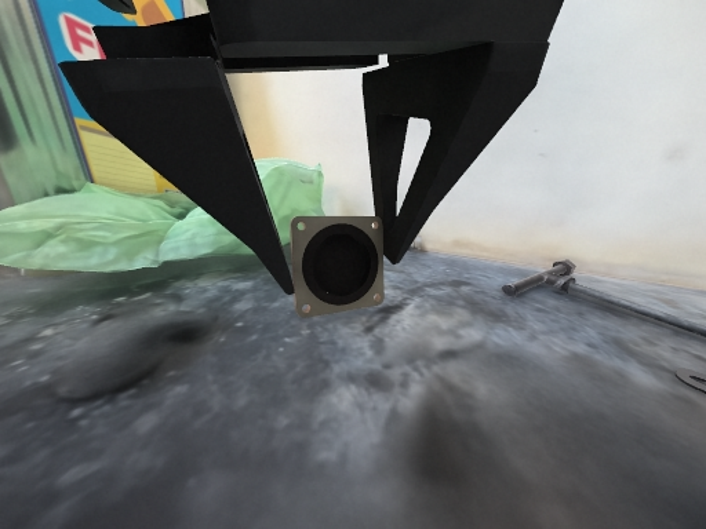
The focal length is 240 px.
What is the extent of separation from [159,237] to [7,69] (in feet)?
0.514

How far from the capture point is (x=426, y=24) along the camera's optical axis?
4.3 centimetres

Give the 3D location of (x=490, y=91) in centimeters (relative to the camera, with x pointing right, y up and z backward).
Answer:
(3.2, 4.0, -5.6)

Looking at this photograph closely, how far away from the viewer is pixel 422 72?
69 millimetres

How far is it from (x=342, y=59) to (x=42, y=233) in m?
0.256

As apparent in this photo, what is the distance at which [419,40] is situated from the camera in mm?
44

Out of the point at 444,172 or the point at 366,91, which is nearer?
the point at 444,172

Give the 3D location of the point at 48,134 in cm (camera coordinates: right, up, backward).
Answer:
(-26.5, 11.4, -21.0)

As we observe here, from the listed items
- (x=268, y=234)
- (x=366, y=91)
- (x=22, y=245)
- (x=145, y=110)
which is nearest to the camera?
(x=145, y=110)

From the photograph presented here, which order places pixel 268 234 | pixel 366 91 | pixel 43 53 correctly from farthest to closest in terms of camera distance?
pixel 43 53
pixel 366 91
pixel 268 234

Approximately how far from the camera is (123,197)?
0.811 ft

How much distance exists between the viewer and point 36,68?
19.8 cm

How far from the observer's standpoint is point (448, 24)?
45 mm

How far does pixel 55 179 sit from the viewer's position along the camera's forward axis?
0.712 ft

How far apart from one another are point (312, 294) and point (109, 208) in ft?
0.829

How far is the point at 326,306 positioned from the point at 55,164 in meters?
0.299

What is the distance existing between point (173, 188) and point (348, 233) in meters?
0.322

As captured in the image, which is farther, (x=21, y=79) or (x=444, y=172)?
(x=21, y=79)

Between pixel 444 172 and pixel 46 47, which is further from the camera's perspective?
pixel 46 47

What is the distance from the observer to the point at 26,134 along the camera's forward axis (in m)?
0.199

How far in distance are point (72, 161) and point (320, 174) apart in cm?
24.1

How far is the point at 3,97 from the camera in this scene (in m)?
0.187

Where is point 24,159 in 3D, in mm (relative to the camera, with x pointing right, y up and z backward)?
(-276, 89, -202)
